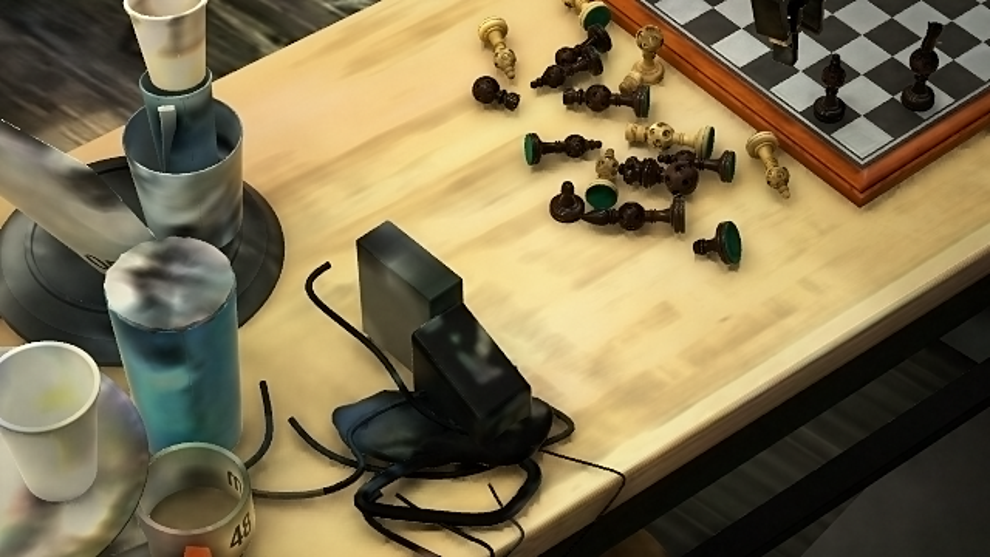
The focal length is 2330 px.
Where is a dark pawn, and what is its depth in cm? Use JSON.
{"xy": [590, 53], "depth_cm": 215.7}
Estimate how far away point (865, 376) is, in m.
2.051
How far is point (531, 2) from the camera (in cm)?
225.2
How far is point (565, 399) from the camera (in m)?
1.902
